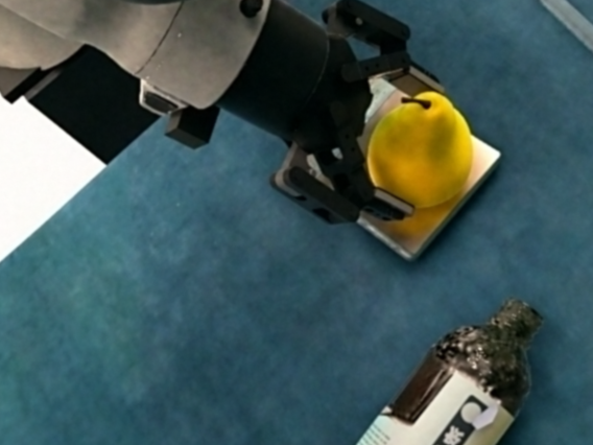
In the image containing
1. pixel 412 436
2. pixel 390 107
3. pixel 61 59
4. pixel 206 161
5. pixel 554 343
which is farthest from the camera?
pixel 61 59

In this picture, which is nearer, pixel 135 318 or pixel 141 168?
pixel 135 318

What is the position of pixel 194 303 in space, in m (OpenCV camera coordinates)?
(-0.084, 0.067, 0.528)

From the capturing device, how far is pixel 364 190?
0.431 meters

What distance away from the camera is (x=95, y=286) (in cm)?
55.6

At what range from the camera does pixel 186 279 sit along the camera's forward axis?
1.761 feet

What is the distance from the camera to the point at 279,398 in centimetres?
48.5

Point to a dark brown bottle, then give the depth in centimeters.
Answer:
(429, 406), 39.7 centimeters

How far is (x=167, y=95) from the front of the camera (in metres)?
0.399

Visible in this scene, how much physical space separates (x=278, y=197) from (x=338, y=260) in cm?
7.6

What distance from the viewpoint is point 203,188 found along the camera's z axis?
561mm

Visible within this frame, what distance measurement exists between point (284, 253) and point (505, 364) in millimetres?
193

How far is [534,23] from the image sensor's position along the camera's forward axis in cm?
53.5

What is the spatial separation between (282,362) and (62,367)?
0.638 feet

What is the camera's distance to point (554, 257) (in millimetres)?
471

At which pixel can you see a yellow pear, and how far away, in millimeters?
(427, 161), 435 millimeters

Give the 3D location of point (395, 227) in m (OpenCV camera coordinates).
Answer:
(0.072, 0.004, 0.490)
